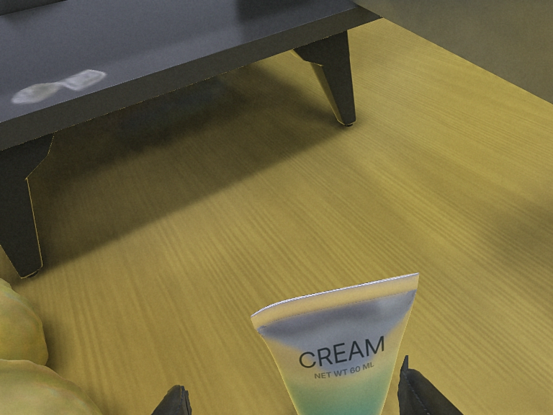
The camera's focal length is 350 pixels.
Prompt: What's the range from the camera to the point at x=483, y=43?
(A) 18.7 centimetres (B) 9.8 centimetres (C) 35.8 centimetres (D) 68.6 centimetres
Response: A

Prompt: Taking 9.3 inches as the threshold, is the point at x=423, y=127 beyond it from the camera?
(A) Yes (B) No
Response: A

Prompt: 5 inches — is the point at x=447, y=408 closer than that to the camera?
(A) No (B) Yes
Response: B

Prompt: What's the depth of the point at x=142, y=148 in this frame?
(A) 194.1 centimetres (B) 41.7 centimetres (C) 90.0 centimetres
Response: B

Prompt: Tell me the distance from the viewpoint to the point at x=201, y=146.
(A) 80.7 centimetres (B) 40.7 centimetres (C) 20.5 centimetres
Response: B

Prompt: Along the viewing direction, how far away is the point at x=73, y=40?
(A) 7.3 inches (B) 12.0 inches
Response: B

